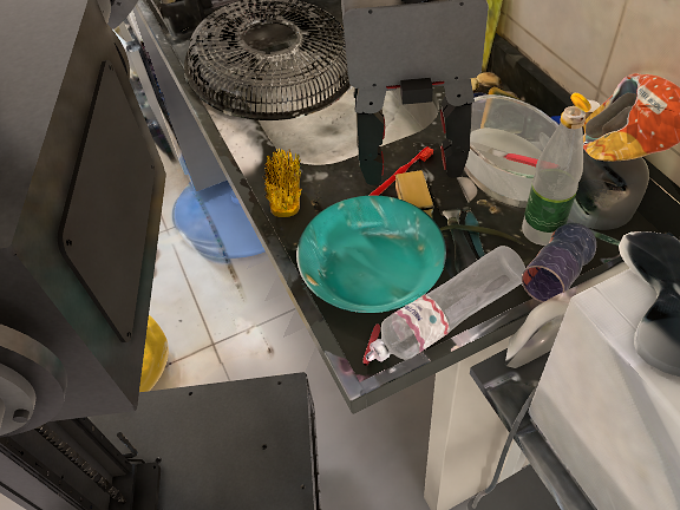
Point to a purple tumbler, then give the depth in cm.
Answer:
[548,280], 89.7 cm

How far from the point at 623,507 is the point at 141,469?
3.137 ft

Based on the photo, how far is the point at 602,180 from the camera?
0.898 m

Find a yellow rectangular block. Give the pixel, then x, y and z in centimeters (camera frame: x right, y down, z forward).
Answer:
(412, 189), at (11.8, -10.6, 100.3)

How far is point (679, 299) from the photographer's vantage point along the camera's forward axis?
0.588 meters

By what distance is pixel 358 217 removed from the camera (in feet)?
3.253

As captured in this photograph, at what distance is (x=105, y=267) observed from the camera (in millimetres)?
541

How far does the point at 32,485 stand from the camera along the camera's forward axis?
931 millimetres

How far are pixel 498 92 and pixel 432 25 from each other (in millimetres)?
427

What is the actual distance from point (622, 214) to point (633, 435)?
0.426 m

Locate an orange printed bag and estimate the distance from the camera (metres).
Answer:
(643, 121), 0.821 metres

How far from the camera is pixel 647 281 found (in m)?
0.616

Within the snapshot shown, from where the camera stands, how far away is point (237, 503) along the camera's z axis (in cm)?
124.5

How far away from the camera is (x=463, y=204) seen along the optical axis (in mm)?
1004

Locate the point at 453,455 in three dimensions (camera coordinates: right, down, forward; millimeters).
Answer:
(236, 414, 1278)

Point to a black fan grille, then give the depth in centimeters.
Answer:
[276, 83], 116.5 centimeters

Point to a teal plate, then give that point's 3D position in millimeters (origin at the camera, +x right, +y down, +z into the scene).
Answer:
[379,268], at (61, 20, 943)

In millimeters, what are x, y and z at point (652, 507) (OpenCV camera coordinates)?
(321, 259, 624)

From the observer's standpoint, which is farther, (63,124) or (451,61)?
(451,61)

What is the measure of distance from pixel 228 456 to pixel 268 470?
9.2 centimetres

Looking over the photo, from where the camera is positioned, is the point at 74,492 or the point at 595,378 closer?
the point at 595,378

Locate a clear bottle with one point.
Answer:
(426,313)

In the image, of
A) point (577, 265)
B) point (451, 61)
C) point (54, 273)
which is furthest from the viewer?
point (577, 265)
